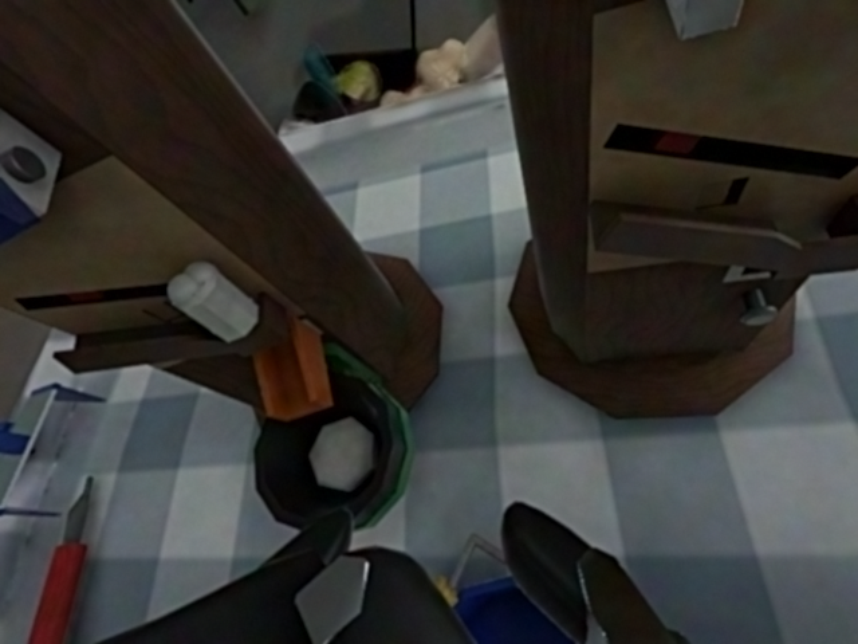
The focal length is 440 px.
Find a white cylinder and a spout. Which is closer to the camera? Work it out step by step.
White cylinder: pixel (188, 287), depth ≈ 13.6 cm
Spout: pixel (291, 379), depth ≈ 18.7 cm
Depths: 13.6 < 18.7
Answer: white cylinder
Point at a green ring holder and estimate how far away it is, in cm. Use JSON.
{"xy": [341, 362], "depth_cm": 21.1}
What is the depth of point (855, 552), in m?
0.19
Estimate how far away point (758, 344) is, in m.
0.21
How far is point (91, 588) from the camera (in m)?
0.28
